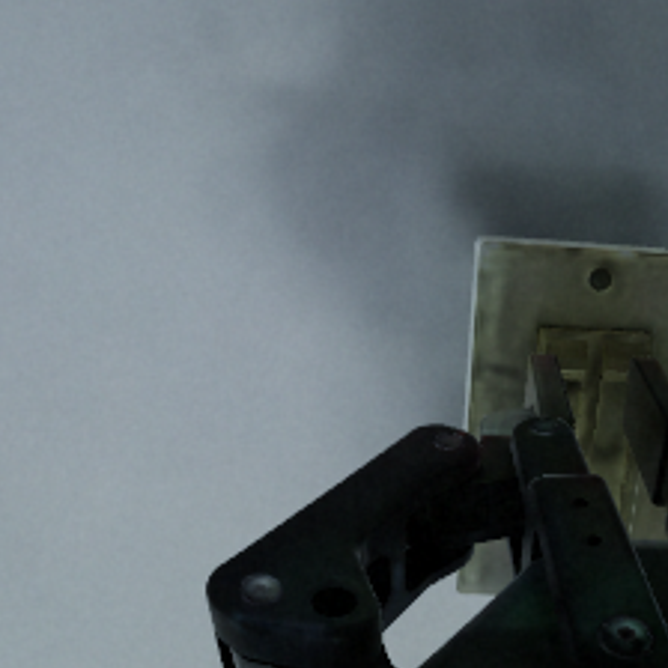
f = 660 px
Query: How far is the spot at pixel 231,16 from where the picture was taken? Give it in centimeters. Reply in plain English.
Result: 22.4 centimetres or so.
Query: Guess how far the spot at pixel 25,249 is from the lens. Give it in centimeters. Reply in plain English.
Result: The depth is 25.6 centimetres.
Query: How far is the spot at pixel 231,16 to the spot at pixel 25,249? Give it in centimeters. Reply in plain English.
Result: 12.4 centimetres or so.
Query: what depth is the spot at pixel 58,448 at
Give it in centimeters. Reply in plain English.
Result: Approximately 27.1 centimetres.
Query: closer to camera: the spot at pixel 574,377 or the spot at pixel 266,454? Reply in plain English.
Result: The spot at pixel 574,377 is closer to the camera.
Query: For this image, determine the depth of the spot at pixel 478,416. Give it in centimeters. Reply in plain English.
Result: 18.9 centimetres or so.
